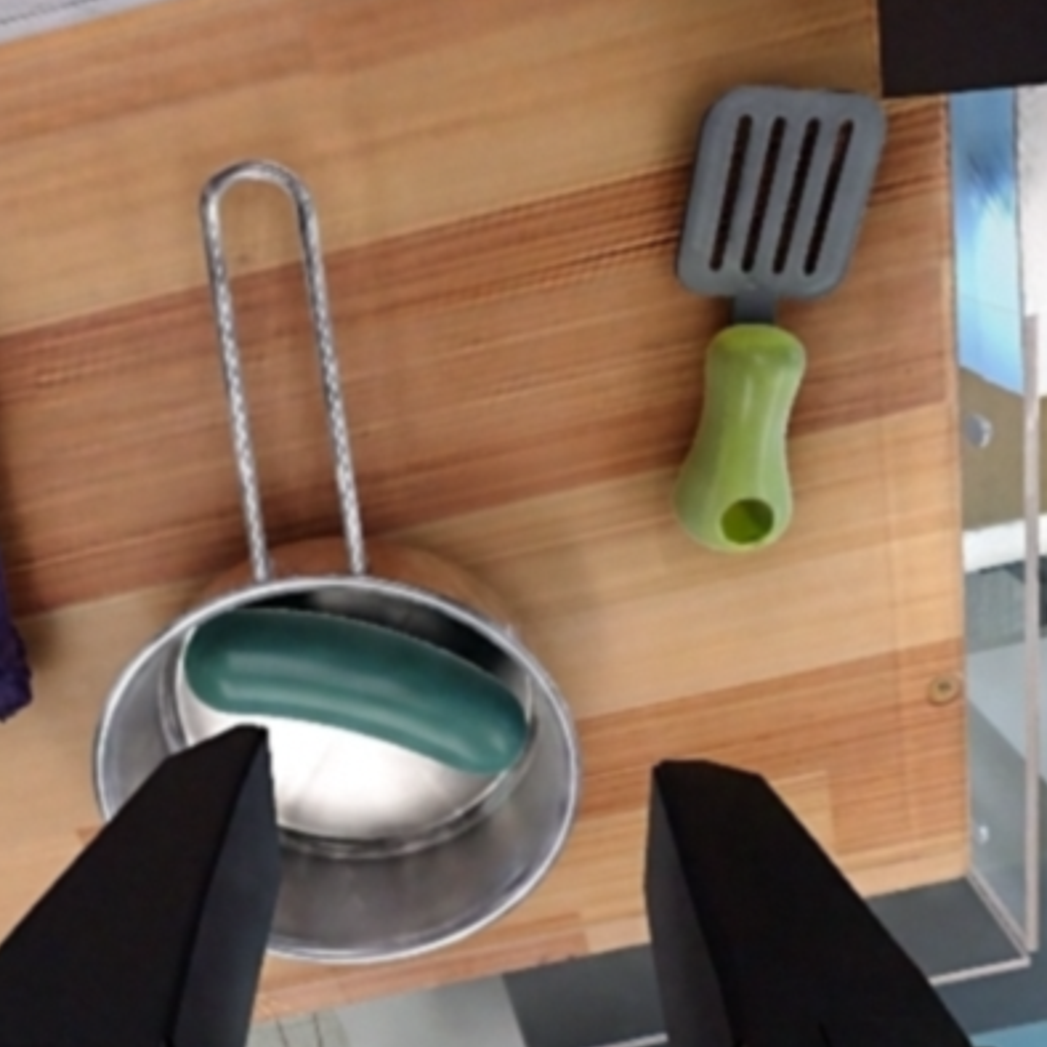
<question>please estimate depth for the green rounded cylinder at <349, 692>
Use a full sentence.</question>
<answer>The green rounded cylinder at <349, 692> has a depth from the camera of 16.7cm.</answer>
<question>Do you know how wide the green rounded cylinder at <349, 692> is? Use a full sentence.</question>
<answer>Measured across, the green rounded cylinder at <349, 692> comes to 2.2cm.</answer>
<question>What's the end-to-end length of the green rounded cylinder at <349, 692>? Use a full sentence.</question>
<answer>Along its longest axis, the green rounded cylinder at <349, 692> measures 7.2cm.</answer>
